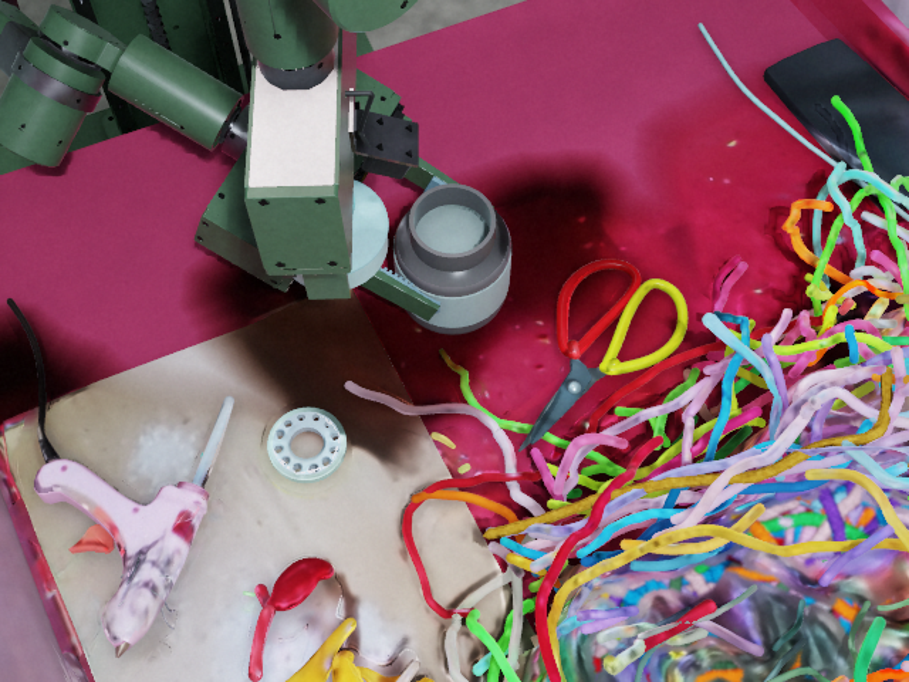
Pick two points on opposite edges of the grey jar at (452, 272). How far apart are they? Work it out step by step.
True span ≈ 10.9 cm
Edge pixels: (452, 183), (452, 334)
Span in the image = 334 - 183 = 151 px
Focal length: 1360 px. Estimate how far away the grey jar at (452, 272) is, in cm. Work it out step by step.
Depth = focal length × true span / span in the image = 1360 × 10.9 / 151 = 98.2 cm
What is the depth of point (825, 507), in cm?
78.0
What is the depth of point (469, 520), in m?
0.89
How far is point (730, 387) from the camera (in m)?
0.84
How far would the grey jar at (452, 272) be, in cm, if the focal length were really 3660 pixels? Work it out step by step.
Depth = focal length × true span / span in the image = 3660 × 10.9 / 151 = 264.2 cm
